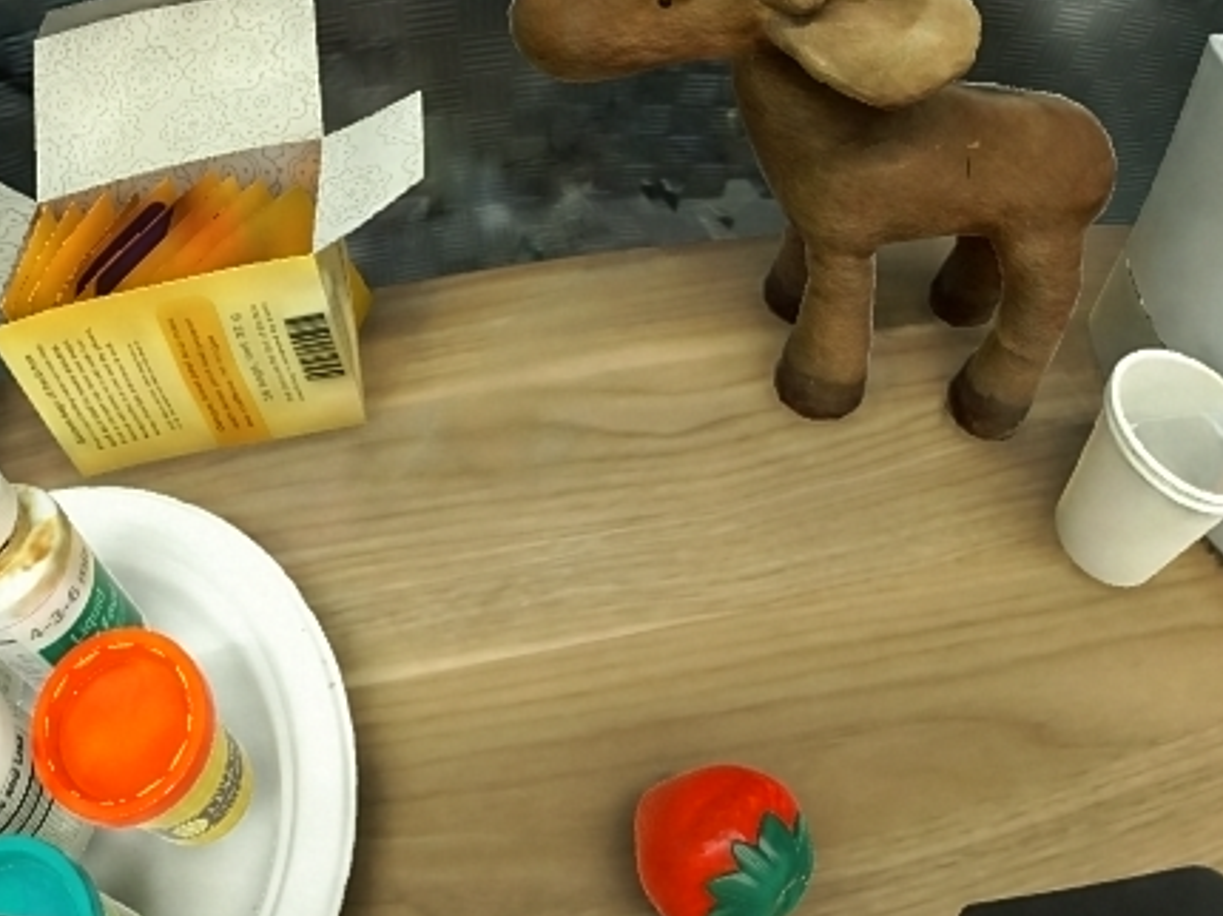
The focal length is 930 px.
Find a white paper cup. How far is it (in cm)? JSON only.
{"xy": [1147, 504], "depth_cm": 24.7}
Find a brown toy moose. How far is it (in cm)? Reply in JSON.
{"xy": [803, 1], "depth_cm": 18.7}
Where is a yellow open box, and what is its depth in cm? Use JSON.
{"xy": [234, 359], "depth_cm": 27.2}
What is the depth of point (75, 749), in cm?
20.6
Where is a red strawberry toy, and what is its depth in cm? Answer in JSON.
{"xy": [701, 871], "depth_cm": 20.6}
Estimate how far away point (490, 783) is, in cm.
25.7
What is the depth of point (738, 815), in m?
0.209
